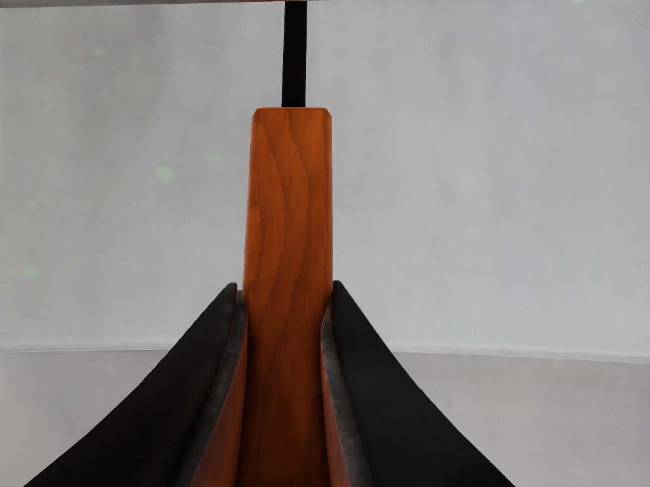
<question>Out of the point at (409, 437) and the wooden-handled utensil located at (285, 325), which is closer in? Reply in plain English.</question>
<answer>Of the point at (409, 437) and the wooden-handled utensil located at (285, 325), nearest the camera position is the point at (409, 437).</answer>
<question>Who's closer to the camera, the point at (253, 472) or the point at (334, 51)? Reply in plain English.</question>
<answer>In the depth comparison of the point at (253, 472) and the point at (334, 51), the closer one is the point at (253, 472).</answer>
<question>please estimate depth for the point at (470, 171)
Reply in plain English.</question>
<answer>Seen from the camera, the point at (470, 171) lies at a depth of 22.1 cm.</answer>
<question>How far does the point at (409, 437) sit from the wooden-handled utensil located at (285, 325)? Reply in plain English.</question>
<answer>The distance from the wooden-handled utensil located at (285, 325) to the point at (409, 437) is 3.5 cm.</answer>
<question>At what distance from the camera does the point at (501, 262) appear? Reply in plain English.</question>
<answer>Measured from the camera, the point at (501, 262) is 22.1 cm away.</answer>
<question>Can you measure the point at (146, 172) to the point at (448, 278)? Reply in plain English.</question>
<answer>The estimated distance from the point at (448, 278) to the point at (146, 172) is 9.6 cm.</answer>
